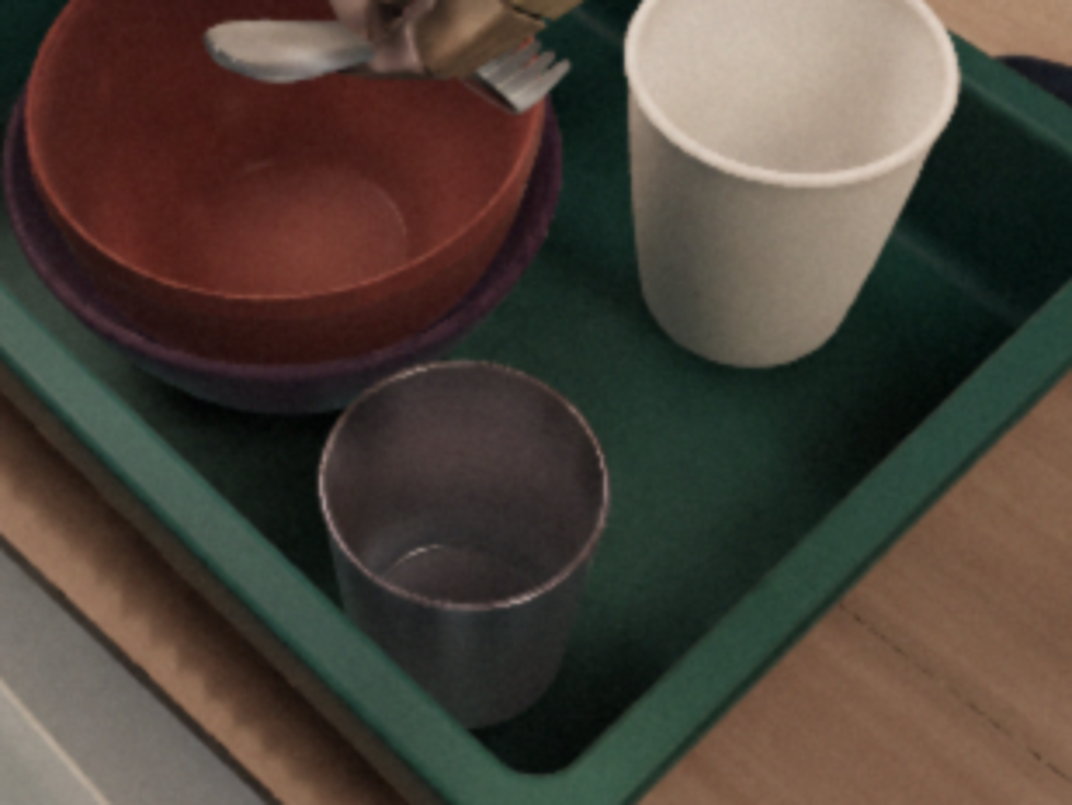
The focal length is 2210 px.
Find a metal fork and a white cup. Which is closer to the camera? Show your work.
Metal fork: pixel (313, 50), depth ~ 39.9 cm
White cup: pixel (785, 154), depth ~ 66.6 cm
Comparison: 39.9 < 66.6
Answer: metal fork
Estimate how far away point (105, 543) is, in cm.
62.6
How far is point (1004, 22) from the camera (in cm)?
73.9
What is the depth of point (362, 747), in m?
0.570
